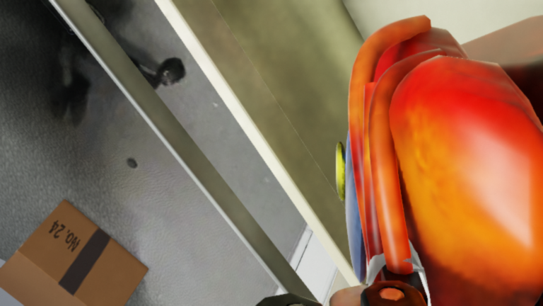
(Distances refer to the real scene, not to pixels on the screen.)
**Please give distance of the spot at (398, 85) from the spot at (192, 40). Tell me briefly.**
~17.7 cm

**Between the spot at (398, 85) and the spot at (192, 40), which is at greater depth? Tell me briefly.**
The spot at (192, 40), I'd say.

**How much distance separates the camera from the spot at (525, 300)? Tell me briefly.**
Depth: 12.0 cm.

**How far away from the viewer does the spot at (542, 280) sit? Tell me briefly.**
Looks like 11.4 cm.

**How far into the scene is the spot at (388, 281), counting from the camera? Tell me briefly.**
12.5 cm from the camera.

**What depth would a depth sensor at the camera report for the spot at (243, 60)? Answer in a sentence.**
The camera is 32.4 cm from the spot at (243, 60).

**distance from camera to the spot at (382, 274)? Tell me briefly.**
Around 13.7 cm.

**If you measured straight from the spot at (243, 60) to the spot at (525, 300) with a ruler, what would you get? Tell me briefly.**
Roughly 22.6 cm in a straight line.

